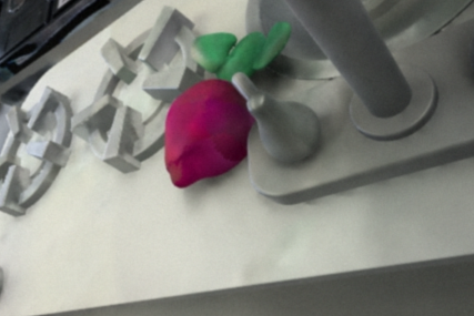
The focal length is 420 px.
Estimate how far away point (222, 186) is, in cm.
26.4
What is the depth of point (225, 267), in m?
0.241
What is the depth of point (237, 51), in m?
0.268
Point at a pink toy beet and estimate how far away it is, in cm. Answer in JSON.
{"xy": [190, 146], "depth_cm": 24.4}
